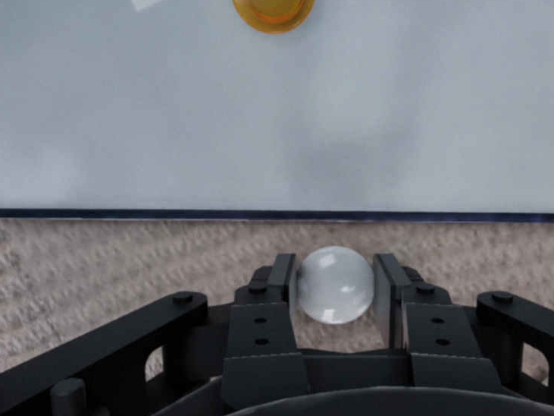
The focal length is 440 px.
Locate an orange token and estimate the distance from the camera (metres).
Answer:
[280,2], 0.157 metres

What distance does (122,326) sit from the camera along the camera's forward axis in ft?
0.330

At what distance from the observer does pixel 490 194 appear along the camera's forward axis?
0.170 m

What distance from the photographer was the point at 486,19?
0.159 m

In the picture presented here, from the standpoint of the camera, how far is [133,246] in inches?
7.55

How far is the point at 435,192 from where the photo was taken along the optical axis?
17.2 cm

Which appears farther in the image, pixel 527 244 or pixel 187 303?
pixel 527 244

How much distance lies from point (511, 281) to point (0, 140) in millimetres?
215

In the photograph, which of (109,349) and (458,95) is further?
(458,95)

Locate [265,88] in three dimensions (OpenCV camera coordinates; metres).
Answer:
(-0.004, -0.046, 0.171)

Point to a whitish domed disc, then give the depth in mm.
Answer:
(334, 292), 154 mm

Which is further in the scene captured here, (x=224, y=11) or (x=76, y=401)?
(x=224, y=11)

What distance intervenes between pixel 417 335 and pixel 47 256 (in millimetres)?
168

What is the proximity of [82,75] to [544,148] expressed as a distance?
182 millimetres

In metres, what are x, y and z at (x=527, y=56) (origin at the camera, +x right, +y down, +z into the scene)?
(0.096, -0.058, 0.160)

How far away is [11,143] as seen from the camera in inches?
7.24

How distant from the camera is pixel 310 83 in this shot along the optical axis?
6.66 inches

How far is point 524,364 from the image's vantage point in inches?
7.31

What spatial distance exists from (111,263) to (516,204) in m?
0.169
